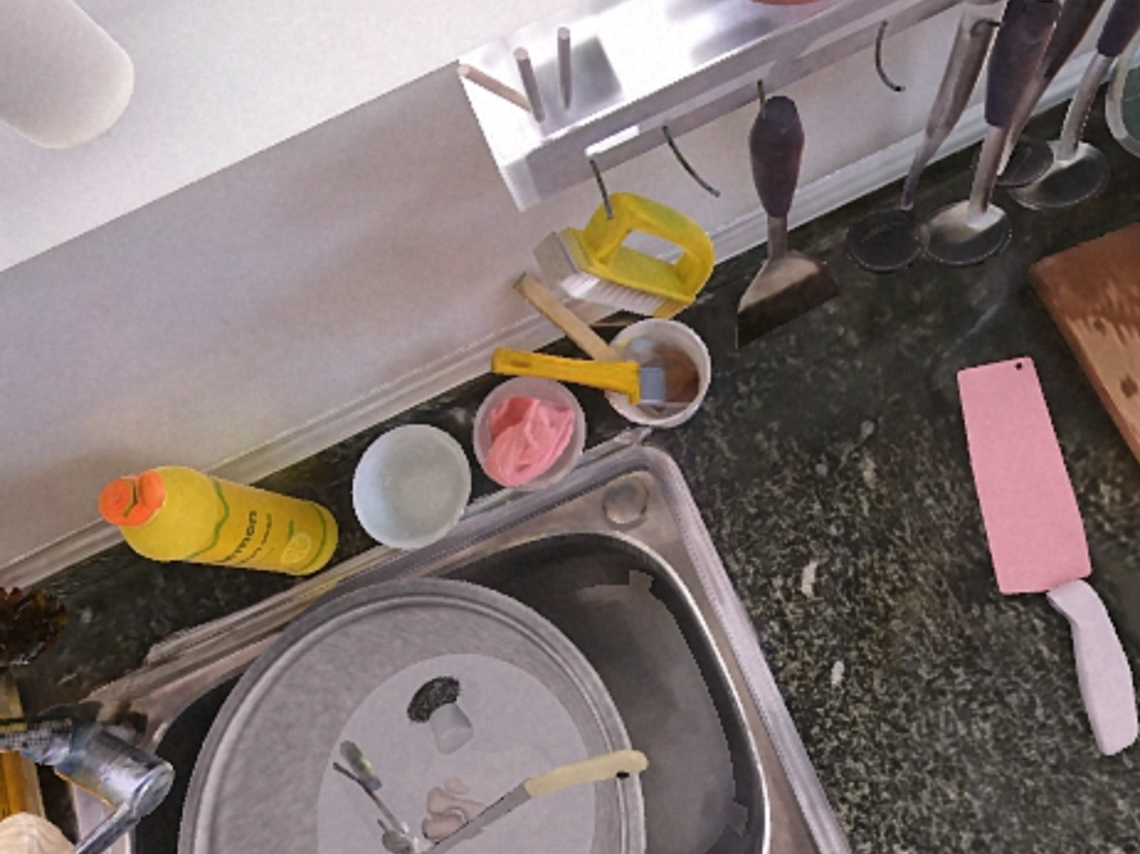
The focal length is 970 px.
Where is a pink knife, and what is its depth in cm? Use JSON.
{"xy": [1054, 541], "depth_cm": 71.9}
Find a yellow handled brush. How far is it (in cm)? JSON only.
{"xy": [637, 393], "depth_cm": 74.7}
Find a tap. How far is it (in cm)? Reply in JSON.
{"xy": [124, 724], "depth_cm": 74.8}
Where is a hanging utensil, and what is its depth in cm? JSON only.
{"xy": [973, 43], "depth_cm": 50.4}
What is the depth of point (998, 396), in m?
0.762
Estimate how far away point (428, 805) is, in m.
0.805
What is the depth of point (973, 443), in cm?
75.2
